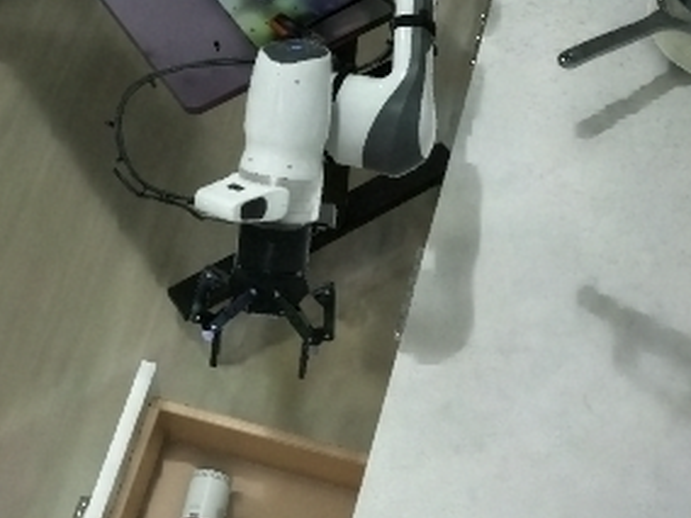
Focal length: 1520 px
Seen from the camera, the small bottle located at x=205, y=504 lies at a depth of 1.82 m.
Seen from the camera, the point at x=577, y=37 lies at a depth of 2.04 m.
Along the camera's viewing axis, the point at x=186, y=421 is 1.85 m out.
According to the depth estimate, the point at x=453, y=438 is 1.73 m from the camera.
